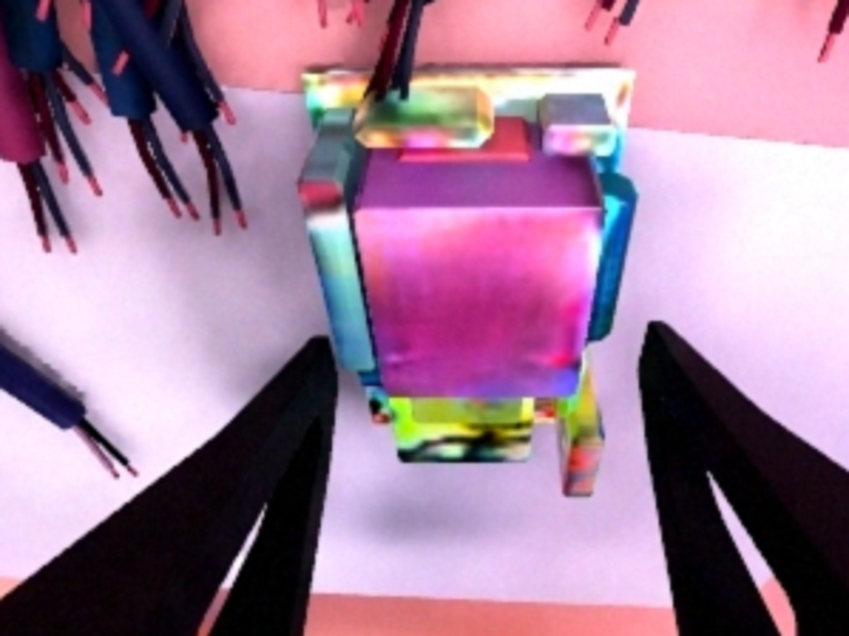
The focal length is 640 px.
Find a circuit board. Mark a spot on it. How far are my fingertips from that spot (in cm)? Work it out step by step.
Where the fingertips would meet: at (487, 350), depth ~ 12.5 cm
Circuit board: at (441, 310), depth ~ 9.7 cm
Ahead = object depth - fingertip depth = 9.7 - 12.5 = -2.8 cm
Right of the fingertips ~ -0.7 cm
Down from the fingertips ~ -0.9 cm
Straight-line distance = sqrt(ahead**2 + right**2 + down**2) = sqrt((-2.8)**2 + (-0.7)**2 + (-0.9)**2) = 3.0 cm
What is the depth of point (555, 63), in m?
0.098
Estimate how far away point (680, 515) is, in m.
0.107
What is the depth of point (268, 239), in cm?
12.0
